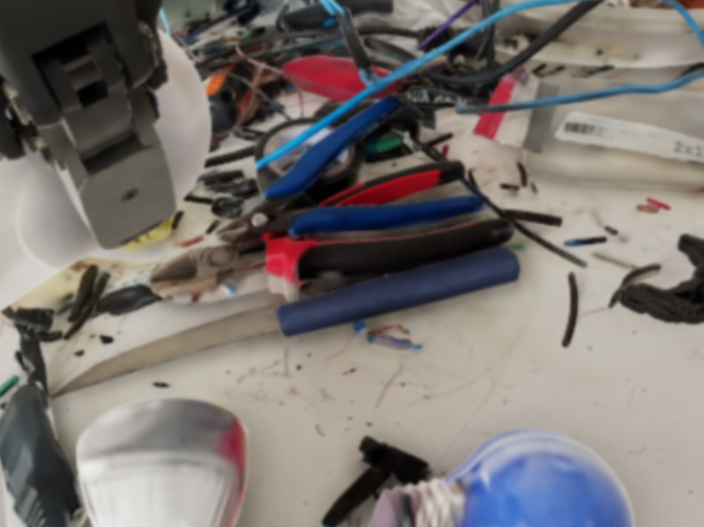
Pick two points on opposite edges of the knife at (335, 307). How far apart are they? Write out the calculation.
Physical size ~ 18.4 cm
Edge pixels: (85, 371), (520, 261)
Size in the image = sqrt((520 - 85)**2 + (371 - 261)**2) = 449 px
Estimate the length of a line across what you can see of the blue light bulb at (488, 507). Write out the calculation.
Physical size ~ 6.8 cm
Edge pixels: (374, 507), (632, 507)
Size in the image = 632 - 374 = 258 px
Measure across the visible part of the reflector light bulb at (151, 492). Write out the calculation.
Physical size ~ 4.7 cm
Edge pixels: (81, 492), (244, 492)
Size in the image = 244 - 81 = 163 px
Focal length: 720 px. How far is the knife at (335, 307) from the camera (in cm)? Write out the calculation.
Distance from the camera = focal length * physical size / size in the image = 720 * 18.4 / 449 = 29.5 cm
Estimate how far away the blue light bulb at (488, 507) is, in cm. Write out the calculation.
Distance from the camera = focal length * physical size / size in the image = 720 * 6.8 / 258 = 19.0 cm
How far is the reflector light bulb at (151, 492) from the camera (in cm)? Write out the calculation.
Distance from the camera = focal length * physical size / size in the image = 720 * 4.7 / 163 = 20.8 cm
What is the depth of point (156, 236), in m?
0.338
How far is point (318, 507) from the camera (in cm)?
23.6
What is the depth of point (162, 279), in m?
0.310
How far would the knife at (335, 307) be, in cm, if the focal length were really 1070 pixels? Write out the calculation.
Distance from the camera = focal length * physical size / size in the image = 1070 * 18.4 / 449 = 43.8 cm
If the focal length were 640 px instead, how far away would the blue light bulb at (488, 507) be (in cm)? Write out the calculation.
Distance from the camera = focal length * physical size / size in the image = 640 * 6.8 / 258 = 16.9 cm
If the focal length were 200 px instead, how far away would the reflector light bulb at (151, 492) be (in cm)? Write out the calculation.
Distance from the camera = focal length * physical size / size in the image = 200 * 4.7 / 163 = 5.8 cm
